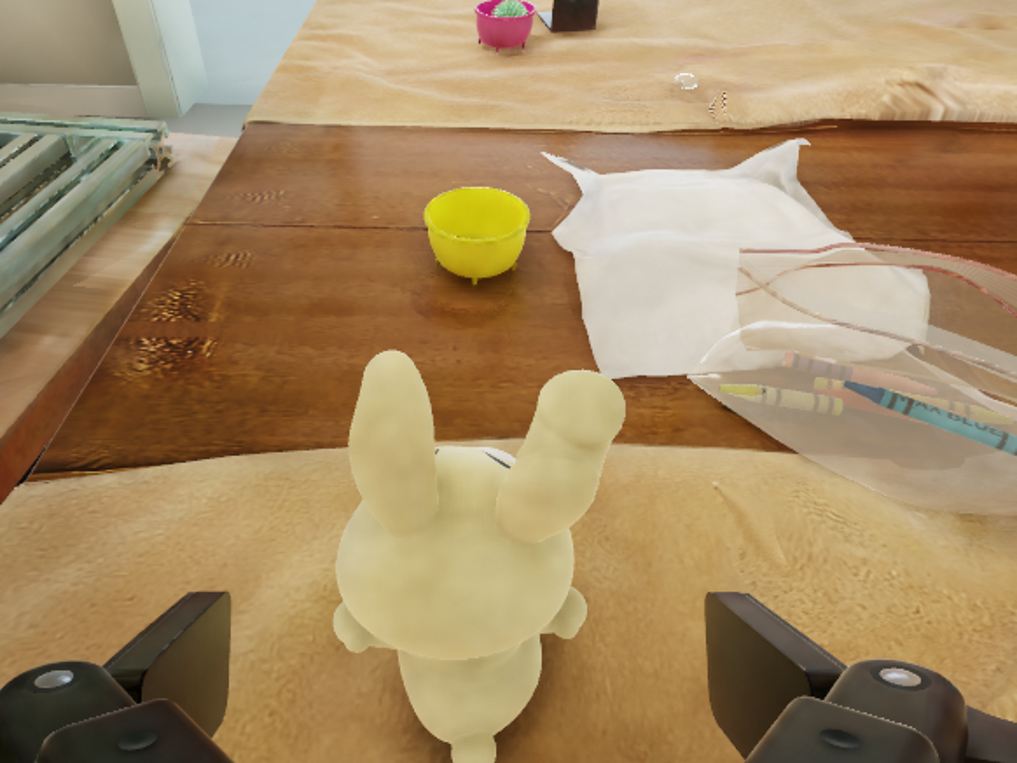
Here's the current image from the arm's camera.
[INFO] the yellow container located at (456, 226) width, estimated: 2.1 in
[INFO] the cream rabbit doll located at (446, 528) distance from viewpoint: 6.5 in
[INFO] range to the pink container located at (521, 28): 26.4 in
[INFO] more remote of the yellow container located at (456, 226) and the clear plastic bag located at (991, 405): The yellow container
